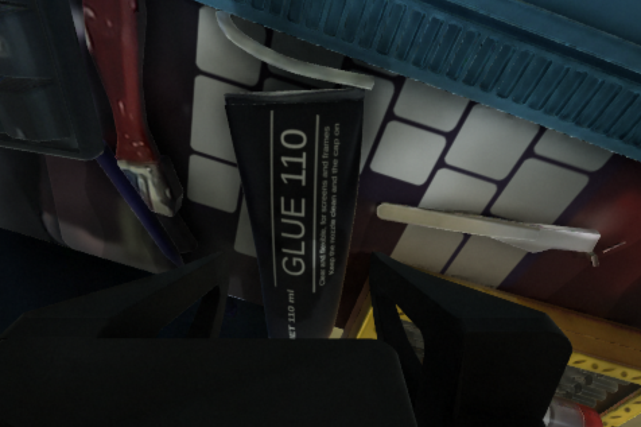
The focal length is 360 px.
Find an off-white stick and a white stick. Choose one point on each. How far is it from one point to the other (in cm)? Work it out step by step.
Off-white stick: at (496, 229), depth ≈ 16.4 cm
White stick: at (556, 236), depth ≈ 16.4 cm
Difference across the image ≈ 2.8 cm
Depth difference = 16.4 − 16.4 = 0.0 cm
Straight-line distance = √(difference across the image² + depth difference²) = √(2.8² + 0.0²) = 2.8 cm
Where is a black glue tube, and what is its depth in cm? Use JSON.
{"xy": [299, 283], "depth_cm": 16.4}
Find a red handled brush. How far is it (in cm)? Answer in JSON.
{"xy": [152, 174], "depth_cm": 16.7}
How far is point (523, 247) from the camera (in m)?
0.169
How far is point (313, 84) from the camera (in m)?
0.146
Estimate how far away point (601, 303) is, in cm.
19.0
